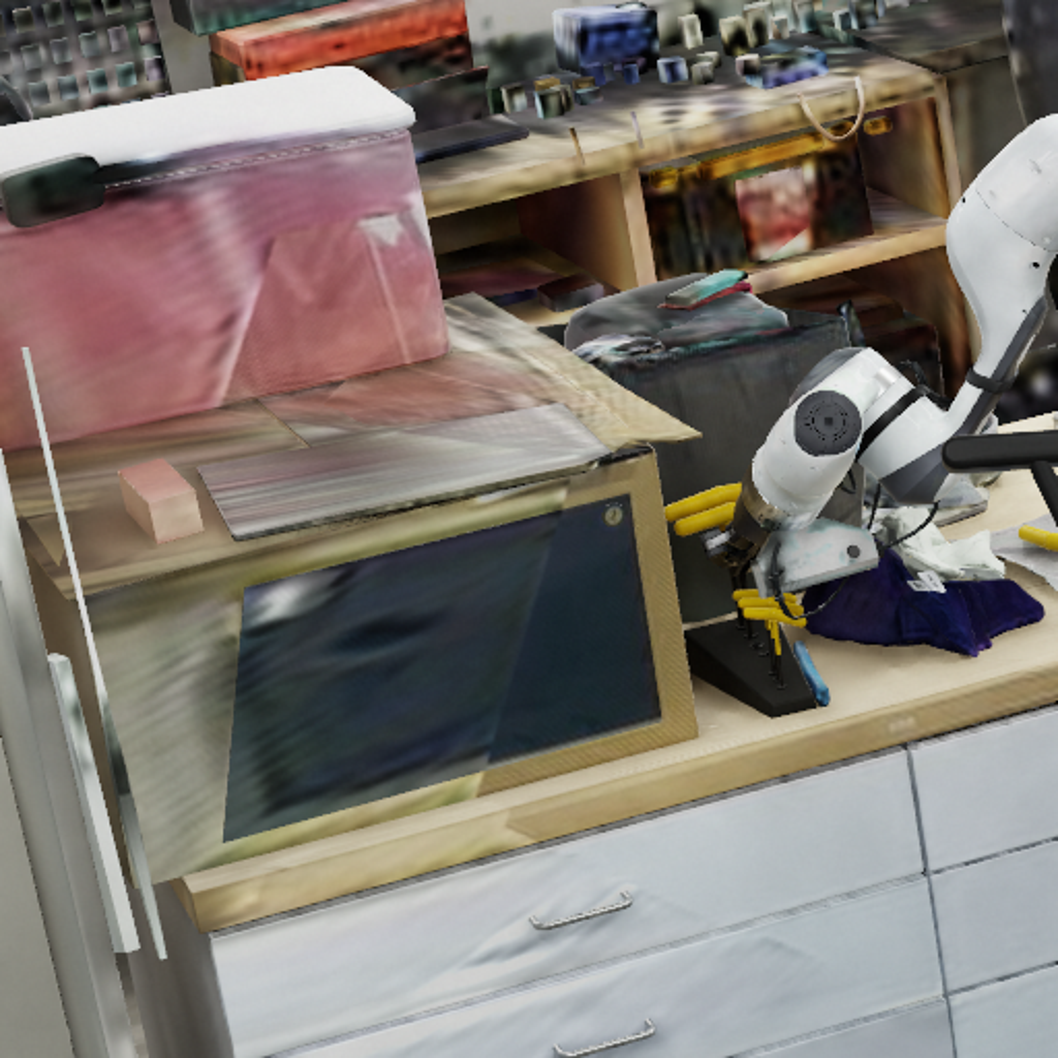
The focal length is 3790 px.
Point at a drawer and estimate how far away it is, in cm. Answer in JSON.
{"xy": [1003, 935], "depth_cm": 407.6}
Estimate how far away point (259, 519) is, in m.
3.845
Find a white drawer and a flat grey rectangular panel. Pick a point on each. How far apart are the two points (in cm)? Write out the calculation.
White drawer: pixel (269, 1009), depth ≈ 385.7 cm
Flat grey rectangular panel: pixel (434, 457), depth ≈ 393.8 cm
Gap across the image ≈ 58.7 cm
Depth gap = 393.8 − 385.7 = 8.1 cm
Straight-line distance = √(gap across the image² + depth gap²) = √(58.7² + 8.1²) = 59.3 cm
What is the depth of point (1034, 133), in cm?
372.9
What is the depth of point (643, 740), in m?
3.956
